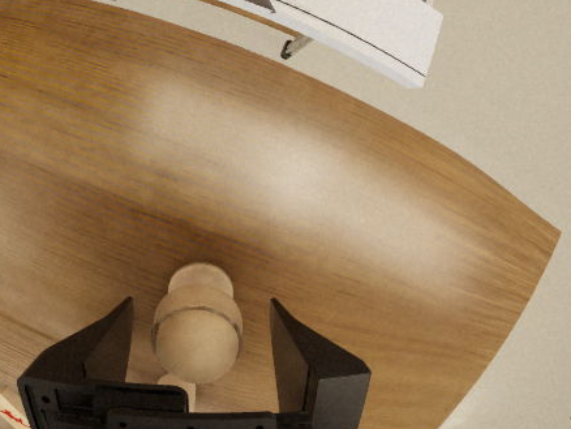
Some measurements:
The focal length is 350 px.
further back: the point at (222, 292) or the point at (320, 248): the point at (320, 248)
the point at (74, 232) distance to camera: 18.9 cm
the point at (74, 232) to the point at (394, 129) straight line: 21.2 cm
